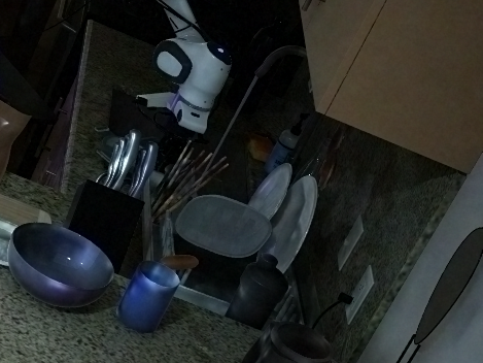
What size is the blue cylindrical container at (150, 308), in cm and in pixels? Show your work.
True size ≈ 13.6 cm
Opposite edges: (131, 328), (163, 265)
Size in the image = √((163 - 131)² + (328 - 265)²) = 71 px
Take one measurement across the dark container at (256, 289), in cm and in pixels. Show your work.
True size ≈ 9.1 cm
Opposite edges: (240, 281), (280, 301)
Size in the image = √((280 - 240)² + (301 - 281)²) = 45 px
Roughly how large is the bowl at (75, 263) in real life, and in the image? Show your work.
True size ≈ 19.9 cm
Opposite edges: (9, 242), (106, 290)
Size in the image = √((106 - 9)² + (290 - 242)²) = 108 px
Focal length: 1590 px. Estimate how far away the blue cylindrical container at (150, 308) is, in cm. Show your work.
Depth = focal length × true size / size in the image = 1590 × 13.6 / 71 = 304.6 cm
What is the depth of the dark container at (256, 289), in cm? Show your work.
Depth = focal length × true size / size in the image = 1590 × 9.1 / 45 = 321.5 cm
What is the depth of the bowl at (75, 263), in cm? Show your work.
Depth = focal length × true size / size in the image = 1590 × 19.9 / 108 = 293.0 cm
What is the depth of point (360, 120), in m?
2.940
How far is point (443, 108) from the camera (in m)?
2.919
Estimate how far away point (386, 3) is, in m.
2.833
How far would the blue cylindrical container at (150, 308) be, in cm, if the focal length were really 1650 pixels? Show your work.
Depth = focal length × true size / size in the image = 1650 × 13.6 / 71 = 316.1 cm
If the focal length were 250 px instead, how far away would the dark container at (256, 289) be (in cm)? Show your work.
Depth = focal length × true size / size in the image = 250 × 9.1 / 45 = 50.6 cm
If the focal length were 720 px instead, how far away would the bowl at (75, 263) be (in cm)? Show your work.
Depth = focal length × true size / size in the image = 720 × 19.9 / 108 = 132.7 cm
